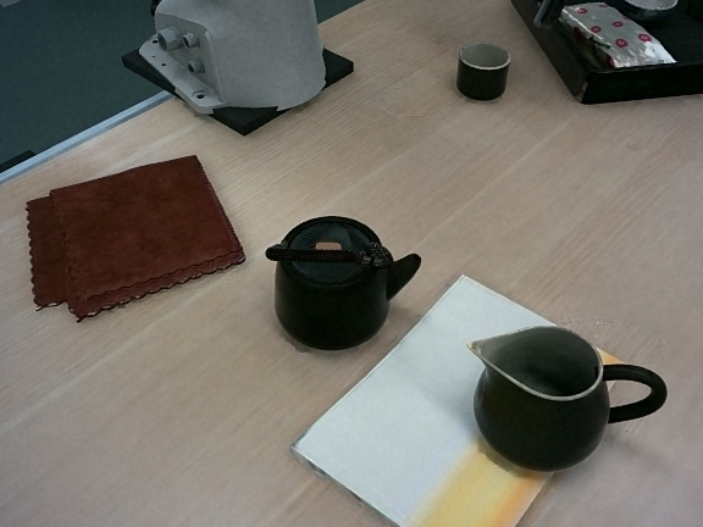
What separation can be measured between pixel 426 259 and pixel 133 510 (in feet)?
0.998

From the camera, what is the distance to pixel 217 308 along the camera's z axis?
0.582 metres

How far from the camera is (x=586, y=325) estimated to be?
567 millimetres

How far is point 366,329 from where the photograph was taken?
1.764ft

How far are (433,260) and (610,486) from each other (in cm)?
23.6

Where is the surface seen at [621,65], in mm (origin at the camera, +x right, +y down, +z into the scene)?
(295, -217, 762)

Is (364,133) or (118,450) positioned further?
(364,133)

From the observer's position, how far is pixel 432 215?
65.9 cm

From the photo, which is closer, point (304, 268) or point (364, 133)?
point (304, 268)

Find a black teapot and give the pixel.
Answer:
[354, 309]

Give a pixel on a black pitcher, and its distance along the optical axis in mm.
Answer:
[515,390], 441 mm

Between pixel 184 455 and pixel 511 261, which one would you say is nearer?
pixel 184 455

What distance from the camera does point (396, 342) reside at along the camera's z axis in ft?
1.825

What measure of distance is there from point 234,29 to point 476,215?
299 millimetres

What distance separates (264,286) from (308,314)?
0.090 m

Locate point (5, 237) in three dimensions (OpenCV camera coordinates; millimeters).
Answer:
(-303, -23, 640)

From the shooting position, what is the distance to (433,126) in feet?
2.484

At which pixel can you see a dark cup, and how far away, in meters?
(493, 60), 0.802 meters

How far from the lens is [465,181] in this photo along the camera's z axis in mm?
693

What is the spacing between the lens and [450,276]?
0.605m

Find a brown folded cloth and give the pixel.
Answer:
(122,255)
